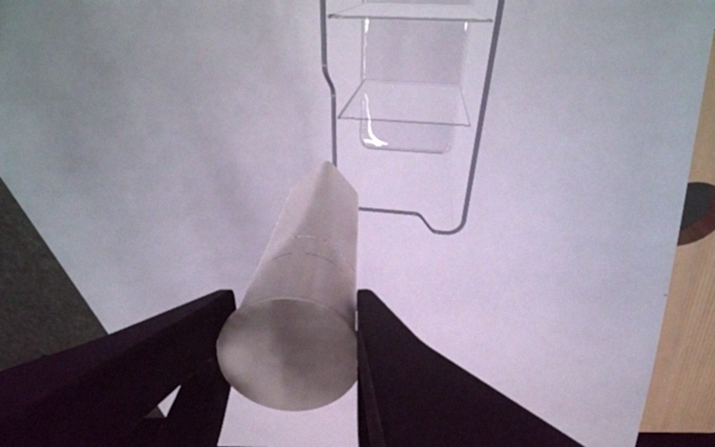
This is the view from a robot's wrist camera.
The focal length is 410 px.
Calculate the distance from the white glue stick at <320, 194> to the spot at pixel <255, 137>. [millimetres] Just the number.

180

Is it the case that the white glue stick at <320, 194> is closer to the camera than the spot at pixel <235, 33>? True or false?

True

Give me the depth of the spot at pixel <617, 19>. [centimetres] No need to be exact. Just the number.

21

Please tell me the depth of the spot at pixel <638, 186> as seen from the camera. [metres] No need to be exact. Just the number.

0.26

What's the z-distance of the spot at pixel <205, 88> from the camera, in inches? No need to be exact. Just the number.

11

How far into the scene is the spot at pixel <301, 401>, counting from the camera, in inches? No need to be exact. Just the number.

3

